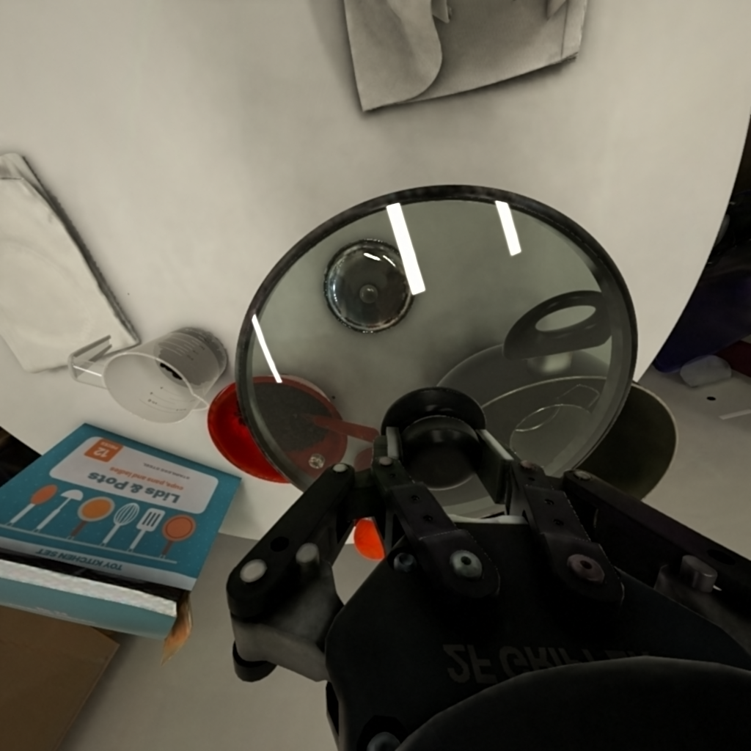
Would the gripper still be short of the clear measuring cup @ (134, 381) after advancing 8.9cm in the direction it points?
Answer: Yes
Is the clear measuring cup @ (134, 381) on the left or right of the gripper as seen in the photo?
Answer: Left
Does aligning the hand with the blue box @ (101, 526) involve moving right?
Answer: No
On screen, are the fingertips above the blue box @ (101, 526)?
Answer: Yes
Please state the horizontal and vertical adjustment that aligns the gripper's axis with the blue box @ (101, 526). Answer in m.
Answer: 0.350m to the left and 0.168m down
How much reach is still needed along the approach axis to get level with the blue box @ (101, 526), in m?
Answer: 0.126m
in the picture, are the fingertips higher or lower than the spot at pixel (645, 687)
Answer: Higher
